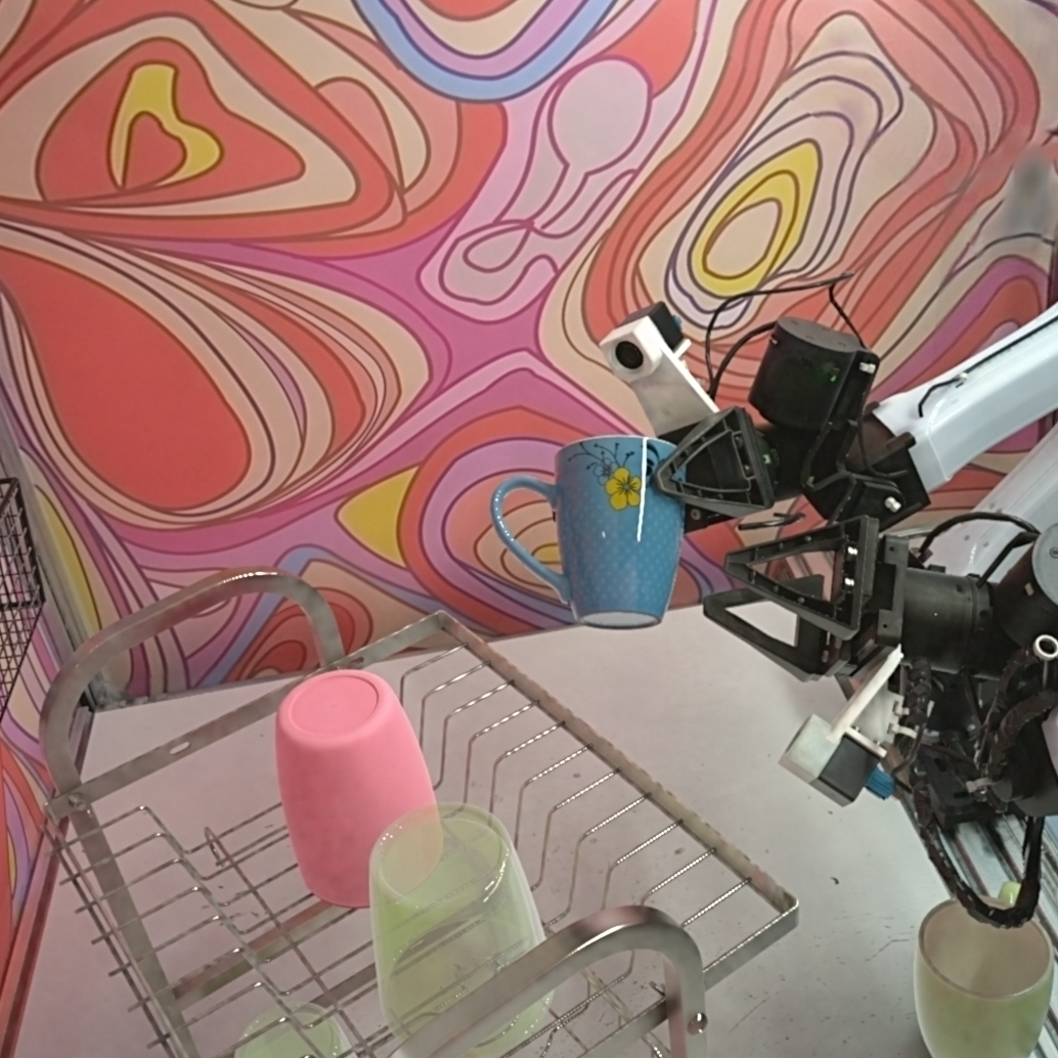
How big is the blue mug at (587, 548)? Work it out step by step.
Physical size ≈ 11.4 cm
Opposite edges: (587, 438), (587, 626)
Size in pixels = 626 - 438 = 188 px
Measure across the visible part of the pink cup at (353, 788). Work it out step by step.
Physical size ≈ 7.3 cm
Opposite edges: (282, 808), (426, 768)
Size in pixels = √((426 - 282)² + (808 - 768)²) = 149 px
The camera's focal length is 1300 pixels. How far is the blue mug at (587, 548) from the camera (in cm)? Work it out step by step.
Distance from the camera = focal length · physical size / size in pixels = 1300 · 11.4 / 188 = 78.8 cm
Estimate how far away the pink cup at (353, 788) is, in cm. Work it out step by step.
Distance from the camera = focal length · physical size / size in pixels = 1300 · 7.3 / 149 = 63.7 cm
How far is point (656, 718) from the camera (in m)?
1.162
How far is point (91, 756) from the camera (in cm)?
121.8
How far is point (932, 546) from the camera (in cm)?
101.2
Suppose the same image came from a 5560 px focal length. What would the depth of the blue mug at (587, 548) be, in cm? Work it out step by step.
Distance from the camera = focal length · physical size / size in pixels = 5560 · 11.4 / 188 = 337.1 cm
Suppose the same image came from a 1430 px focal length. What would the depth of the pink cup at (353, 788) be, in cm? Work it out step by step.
Distance from the camera = focal length · physical size / size in pixels = 1430 · 7.3 / 149 = 70.1 cm
